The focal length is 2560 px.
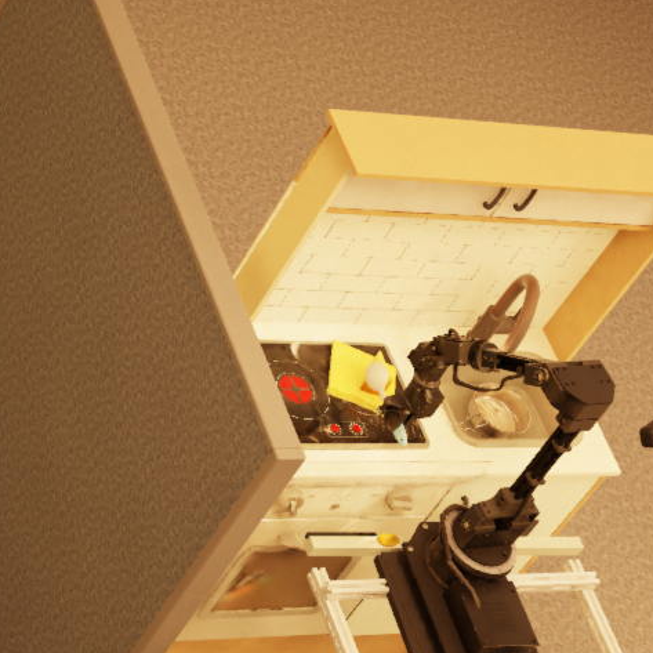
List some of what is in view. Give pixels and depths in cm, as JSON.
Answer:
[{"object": "yellow folded cloth", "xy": [344, 361], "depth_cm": 371.6}]

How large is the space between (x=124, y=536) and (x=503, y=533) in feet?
1.73

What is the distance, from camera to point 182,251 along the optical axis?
341.5 cm

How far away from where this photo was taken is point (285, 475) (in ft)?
10.62

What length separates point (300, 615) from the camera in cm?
388.0

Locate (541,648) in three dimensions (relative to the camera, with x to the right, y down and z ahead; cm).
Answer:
(37.7, 56.2, 446.9)

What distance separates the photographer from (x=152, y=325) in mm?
3480

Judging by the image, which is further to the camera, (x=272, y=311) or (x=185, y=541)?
(x=272, y=311)

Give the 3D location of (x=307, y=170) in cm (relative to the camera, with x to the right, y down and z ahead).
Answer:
(-2.6, -21.0, 345.5)

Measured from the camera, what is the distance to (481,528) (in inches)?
133.72

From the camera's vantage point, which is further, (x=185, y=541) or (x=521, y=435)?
(x=521, y=435)

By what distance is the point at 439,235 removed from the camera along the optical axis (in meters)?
3.69

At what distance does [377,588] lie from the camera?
3.46m

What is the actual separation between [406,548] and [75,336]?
22.98 inches

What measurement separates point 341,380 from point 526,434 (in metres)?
0.37

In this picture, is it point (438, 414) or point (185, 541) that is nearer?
point (185, 541)

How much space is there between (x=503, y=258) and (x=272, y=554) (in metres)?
0.56

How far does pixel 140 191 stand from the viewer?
11.540 feet
